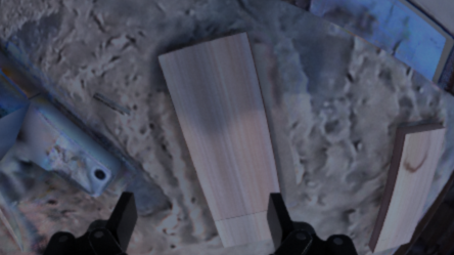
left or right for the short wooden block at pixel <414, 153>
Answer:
Right, I think.
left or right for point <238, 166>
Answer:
Right, I think.
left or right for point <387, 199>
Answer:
Right, I think.
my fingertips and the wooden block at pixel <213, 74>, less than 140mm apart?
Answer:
Yes
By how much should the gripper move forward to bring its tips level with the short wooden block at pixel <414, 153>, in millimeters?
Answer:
76mm along the approach axis.
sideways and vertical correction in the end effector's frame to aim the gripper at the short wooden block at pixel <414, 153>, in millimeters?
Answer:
You'd move 247mm right and 12mm down.
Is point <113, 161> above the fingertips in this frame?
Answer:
Yes.
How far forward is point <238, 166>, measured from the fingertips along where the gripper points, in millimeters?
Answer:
Still 69mm.
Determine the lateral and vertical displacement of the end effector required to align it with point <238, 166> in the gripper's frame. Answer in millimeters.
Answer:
It's 32mm right and 17mm down in the gripper's frame.
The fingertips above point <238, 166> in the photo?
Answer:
No.
